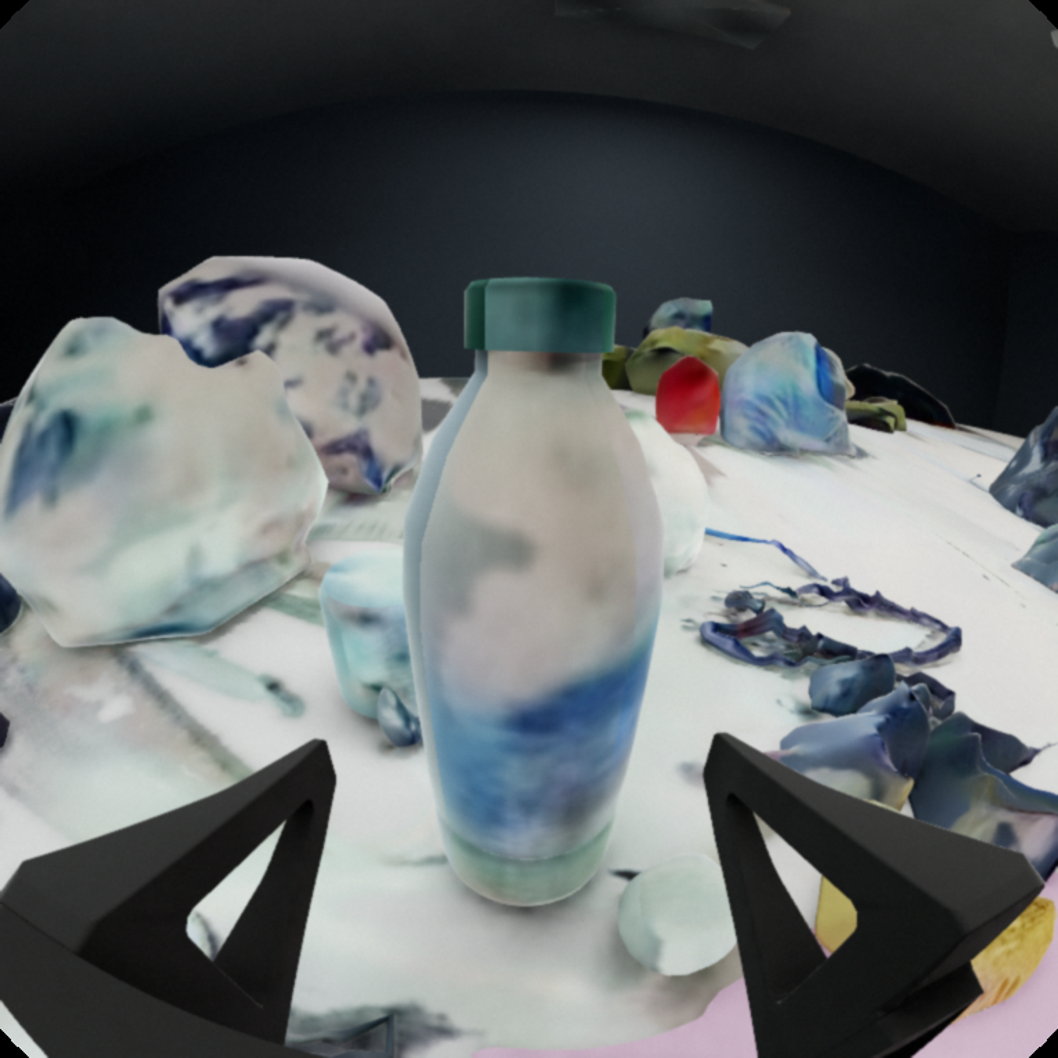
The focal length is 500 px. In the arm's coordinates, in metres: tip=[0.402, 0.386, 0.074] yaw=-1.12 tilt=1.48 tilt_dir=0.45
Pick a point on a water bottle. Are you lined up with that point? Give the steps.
Water bottle: pixel (507, 550)
Where the gripper would land if it went straight down: (517, 929)
Error right in the image: about -0.003 m
Error up in the image: about 0.012 m
Image right, in the arm's axes = (cos(yaw), sin(yaw)) = (cos(-1.12), sin(-1.12)) = (0.436, -0.900)
Image up, in the arm's axes = (-sin(yaw), cos(yaw)) = (0.900, 0.436)
Move = error right * image right + error up * image up = -0.003 * (0.436, -0.900) + 0.012 * (0.900, 0.436) = (0.009, 0.008) m
Target = tip + move = (0.402, 0.386) + (0.009, 0.008) = (0.411, 0.394) m
Length of the move = sqrt(0.009^2 + 0.008^2) = 0.012 m
Lined up (within 0.02 m)? 0.012 < 0.02, so yes
